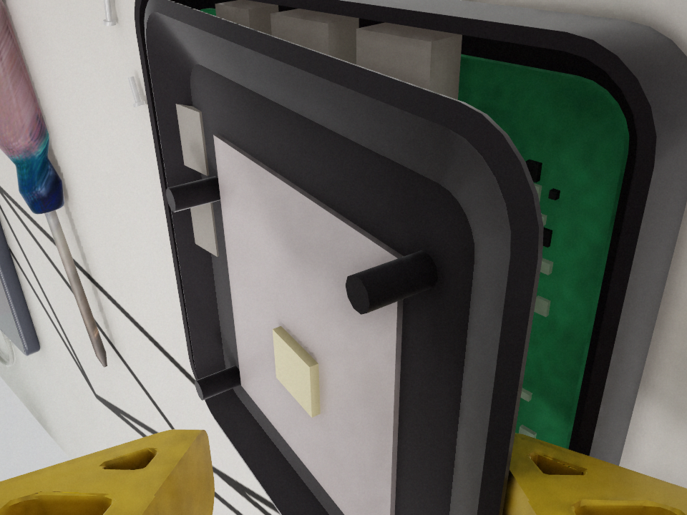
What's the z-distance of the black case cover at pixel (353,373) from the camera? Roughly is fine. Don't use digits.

Eleven centimetres

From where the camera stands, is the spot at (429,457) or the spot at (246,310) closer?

The spot at (429,457)

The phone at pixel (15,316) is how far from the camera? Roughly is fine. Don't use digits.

Thirty-eight centimetres

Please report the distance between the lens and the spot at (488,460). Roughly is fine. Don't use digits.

Eight centimetres

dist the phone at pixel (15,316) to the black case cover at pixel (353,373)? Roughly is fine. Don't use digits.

Thirty-three centimetres

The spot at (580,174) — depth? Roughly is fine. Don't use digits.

Nine centimetres

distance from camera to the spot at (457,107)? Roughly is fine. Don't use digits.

Seven centimetres

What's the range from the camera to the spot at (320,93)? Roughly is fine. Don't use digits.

Nine centimetres

